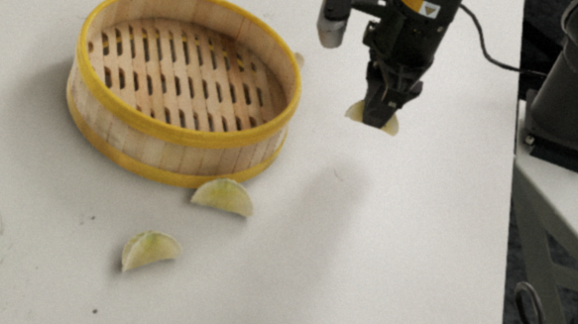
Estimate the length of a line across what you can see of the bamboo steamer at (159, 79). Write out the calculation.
Real size ~ 20.6 cm
Endpoints: (75, 52), (289, 123)
Size in pixels = sqrt((289 - 75)**2 + (123 - 52)**2) = 225 px
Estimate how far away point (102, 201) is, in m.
1.010
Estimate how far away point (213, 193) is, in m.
1.031
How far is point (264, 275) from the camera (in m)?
1.000
